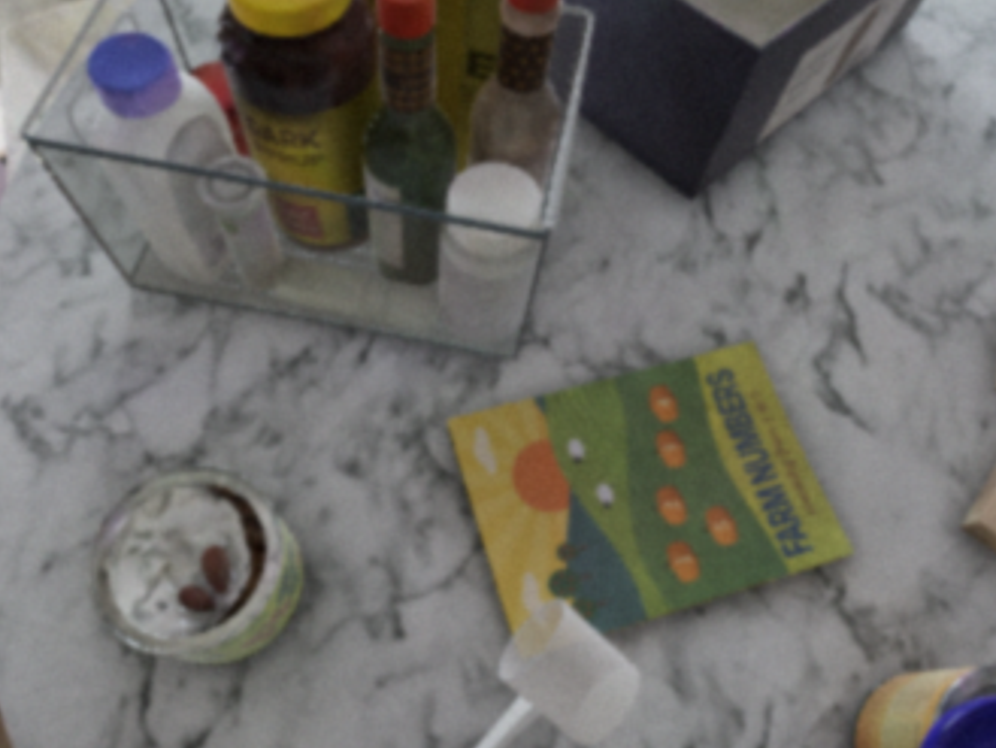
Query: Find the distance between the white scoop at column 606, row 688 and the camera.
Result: 307 mm
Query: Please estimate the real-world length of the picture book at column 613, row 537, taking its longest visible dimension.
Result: 190 mm
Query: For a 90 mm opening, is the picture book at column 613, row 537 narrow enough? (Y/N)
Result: N
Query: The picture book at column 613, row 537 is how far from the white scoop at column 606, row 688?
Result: 88 mm
